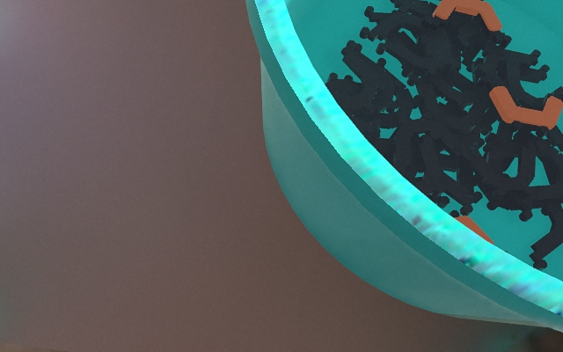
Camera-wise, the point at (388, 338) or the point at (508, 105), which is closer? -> point at (388, 338)
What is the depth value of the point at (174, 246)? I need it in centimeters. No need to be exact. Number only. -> 27
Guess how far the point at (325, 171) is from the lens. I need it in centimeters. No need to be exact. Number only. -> 21
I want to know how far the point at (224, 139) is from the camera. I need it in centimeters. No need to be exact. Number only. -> 30
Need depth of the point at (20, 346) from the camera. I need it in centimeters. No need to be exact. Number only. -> 24
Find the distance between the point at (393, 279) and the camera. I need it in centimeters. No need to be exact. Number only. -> 24
